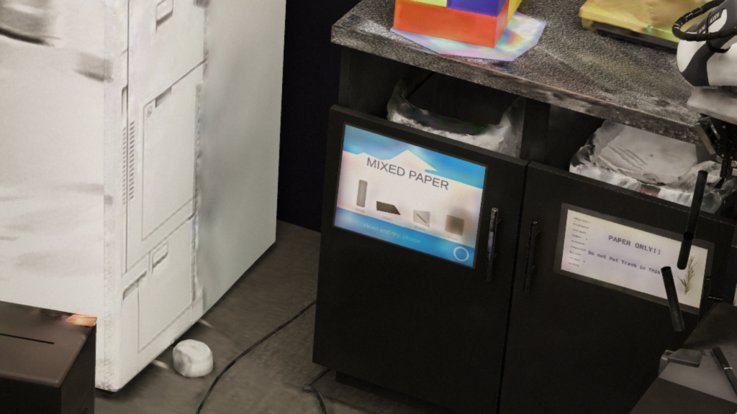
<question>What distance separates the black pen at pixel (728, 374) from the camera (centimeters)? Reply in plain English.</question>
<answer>In this image, the depth of the black pen at pixel (728, 374) is roughly 368 centimetres.</answer>
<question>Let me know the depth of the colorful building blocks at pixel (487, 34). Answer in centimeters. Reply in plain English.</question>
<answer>From where the picture was taken, the colorful building blocks at pixel (487, 34) is about 435 centimetres away.</answer>
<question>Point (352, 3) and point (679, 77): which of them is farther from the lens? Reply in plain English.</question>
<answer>In terms of distance to the camera, between point (352, 3) and point (679, 77) the larger belongs to point (352, 3).</answer>
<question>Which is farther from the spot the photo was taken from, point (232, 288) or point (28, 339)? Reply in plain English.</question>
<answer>Of the two, point (232, 288) and point (28, 339), the farther is point (232, 288).</answer>
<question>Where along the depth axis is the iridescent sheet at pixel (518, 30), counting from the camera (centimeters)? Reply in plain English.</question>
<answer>From the lens, the iridescent sheet at pixel (518, 30) is about 443 centimetres away.</answer>
